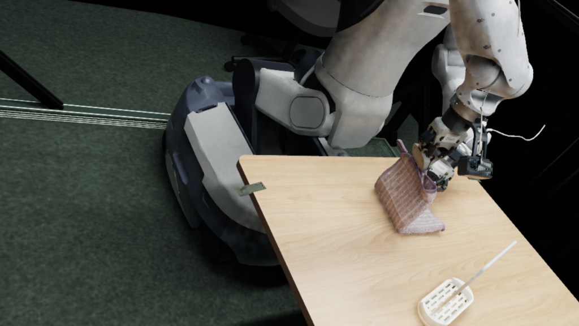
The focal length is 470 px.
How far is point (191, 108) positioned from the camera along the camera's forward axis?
1558 millimetres

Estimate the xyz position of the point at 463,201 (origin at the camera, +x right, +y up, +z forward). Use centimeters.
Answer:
(48.3, -10.6, 129.8)

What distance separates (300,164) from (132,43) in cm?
158.2

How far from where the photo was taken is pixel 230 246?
1.455 metres

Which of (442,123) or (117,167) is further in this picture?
(117,167)

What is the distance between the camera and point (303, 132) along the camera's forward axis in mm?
1375

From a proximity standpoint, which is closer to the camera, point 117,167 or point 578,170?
point 117,167

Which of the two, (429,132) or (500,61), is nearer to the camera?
(500,61)

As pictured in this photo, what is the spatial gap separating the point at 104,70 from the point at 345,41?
1321 mm

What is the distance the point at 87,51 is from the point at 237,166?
1.461 metres

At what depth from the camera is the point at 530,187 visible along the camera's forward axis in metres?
2.360

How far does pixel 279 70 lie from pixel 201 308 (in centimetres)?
81.7

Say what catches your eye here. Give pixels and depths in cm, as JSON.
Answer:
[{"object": "white towel rack", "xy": [440, 314], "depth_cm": 91.9}]

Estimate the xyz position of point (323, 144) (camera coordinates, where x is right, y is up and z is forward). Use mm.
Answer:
(124, 69, 1693)

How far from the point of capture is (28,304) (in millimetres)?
1247

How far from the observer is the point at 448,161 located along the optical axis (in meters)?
1.188

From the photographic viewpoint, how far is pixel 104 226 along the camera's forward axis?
1.513 m

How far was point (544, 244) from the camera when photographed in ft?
7.487
